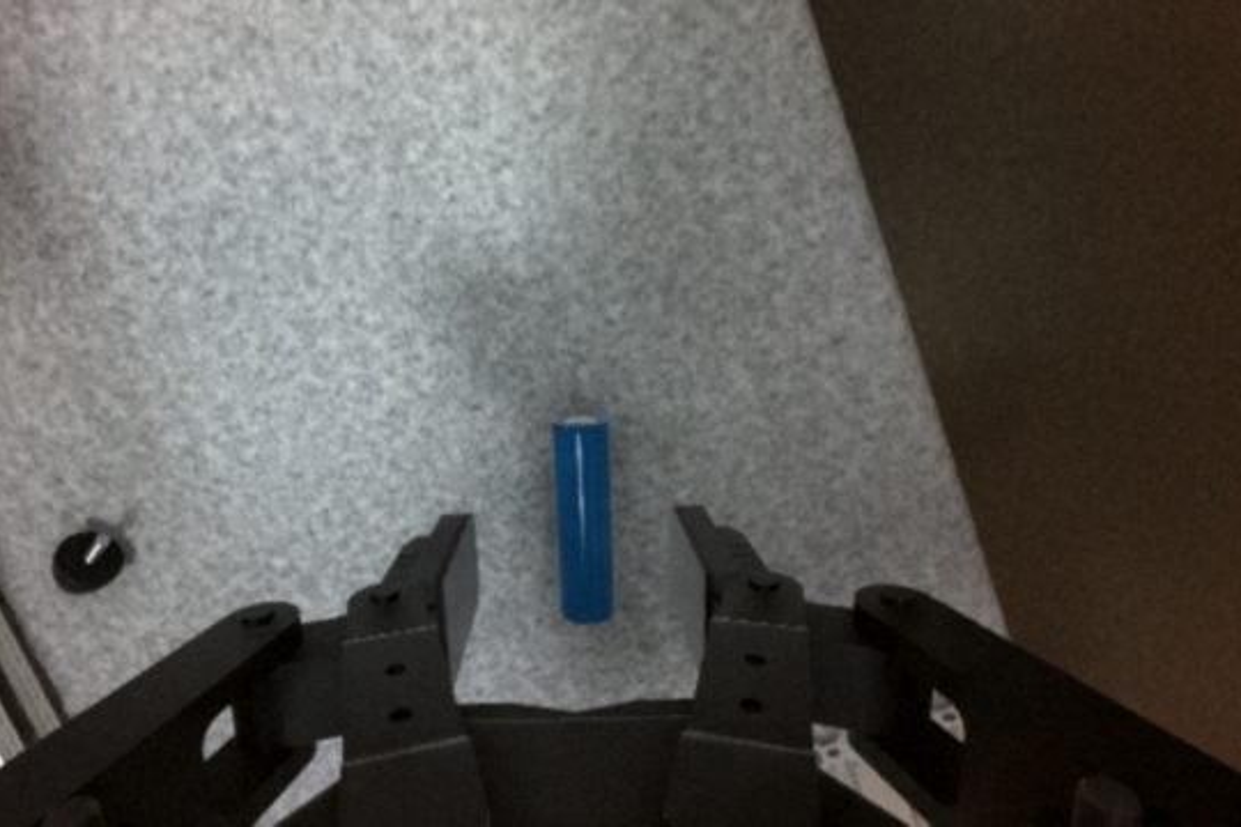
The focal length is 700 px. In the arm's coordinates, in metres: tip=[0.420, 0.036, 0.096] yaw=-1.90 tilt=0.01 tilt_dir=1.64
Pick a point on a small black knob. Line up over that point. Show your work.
Small black knob: at (93, 566)
Spot straight below the gripper: (572, 479)
Offset right in the image ≈ -0.155 m
Offset up in the image ≈ -0.026 m
Image right, in the arm's axes = (cos(yaw), sin(yaw)) = (cos(-1.90), sin(-1.90)) = (-0.323, -0.946)
Image up, in the arm's axes = (-sin(yaw), cos(yaw)) = (0.946, -0.323)
Move = offset right × image right + offset up × image up = -0.155 × (-0.323, -0.946) + (-0.026) × (0.946, -0.323) = (0.025, 0.155) m
Goal = tip + move = (0.420, 0.036) + (0.025, 0.155) = (0.445, 0.191) m
Distance to move = √(0.025² + 0.155²) = 0.157 m
Lined up before the move (within 0.02 m)? 0.157 ≥ 0.02, so no
